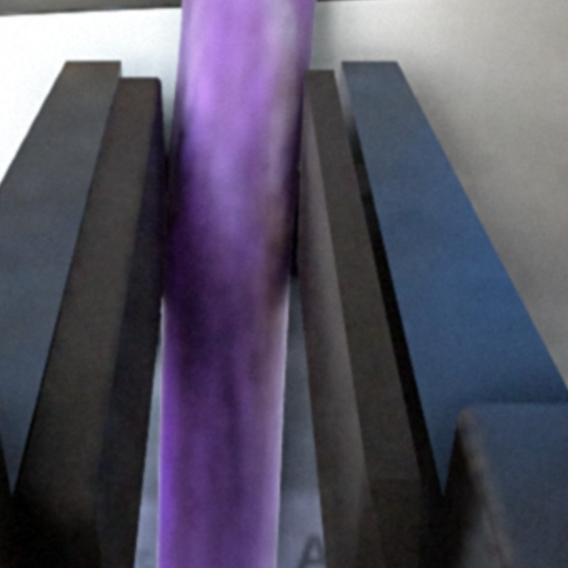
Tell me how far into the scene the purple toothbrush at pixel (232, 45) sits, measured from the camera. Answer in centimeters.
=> 6.8 cm
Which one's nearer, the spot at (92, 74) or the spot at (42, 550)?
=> the spot at (42, 550)
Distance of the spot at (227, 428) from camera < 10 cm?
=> yes
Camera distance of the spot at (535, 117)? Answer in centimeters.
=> 8.1 cm
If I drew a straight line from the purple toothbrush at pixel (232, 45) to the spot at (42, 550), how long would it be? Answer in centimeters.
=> 4.1 cm
